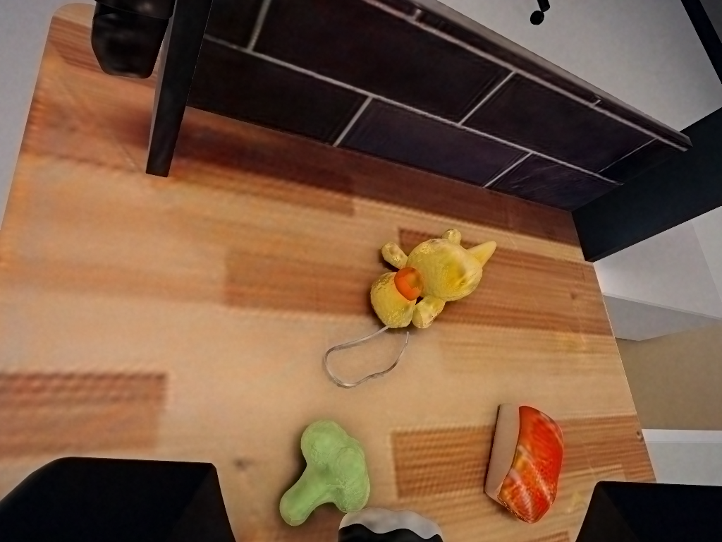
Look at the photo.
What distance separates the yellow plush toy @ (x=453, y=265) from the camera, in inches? 9.2
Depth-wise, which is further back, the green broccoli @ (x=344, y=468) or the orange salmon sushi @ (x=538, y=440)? orange salmon sushi
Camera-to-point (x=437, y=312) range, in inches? 9.3
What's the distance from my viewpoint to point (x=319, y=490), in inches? 6.9
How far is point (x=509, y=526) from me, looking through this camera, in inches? 9.2
